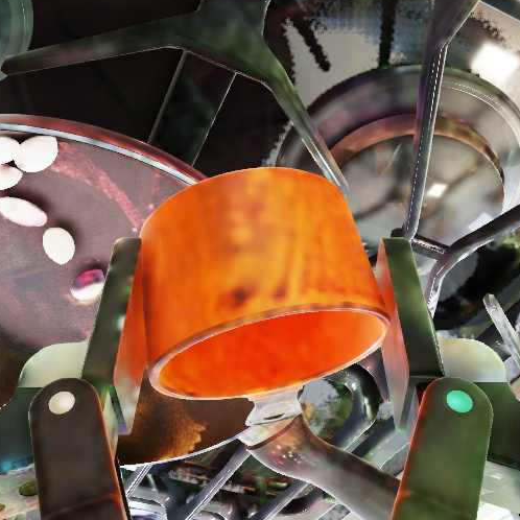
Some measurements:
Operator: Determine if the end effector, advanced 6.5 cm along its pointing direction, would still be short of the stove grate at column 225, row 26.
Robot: Yes
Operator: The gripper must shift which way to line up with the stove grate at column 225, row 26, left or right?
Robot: Left
